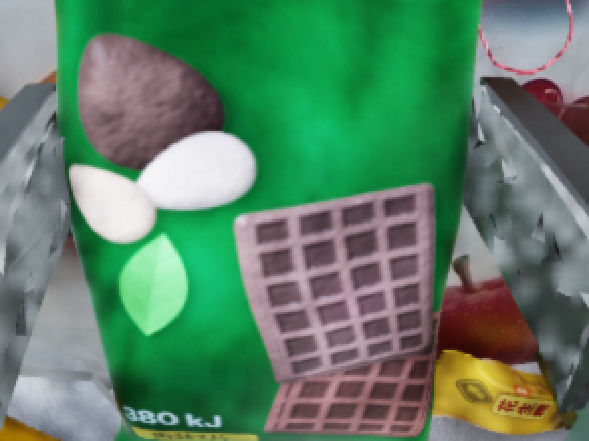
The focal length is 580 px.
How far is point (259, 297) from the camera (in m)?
0.070
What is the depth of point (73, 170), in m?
0.063
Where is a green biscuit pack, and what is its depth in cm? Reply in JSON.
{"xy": [204, 156], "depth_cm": 6.3}
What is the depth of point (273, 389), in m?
0.077
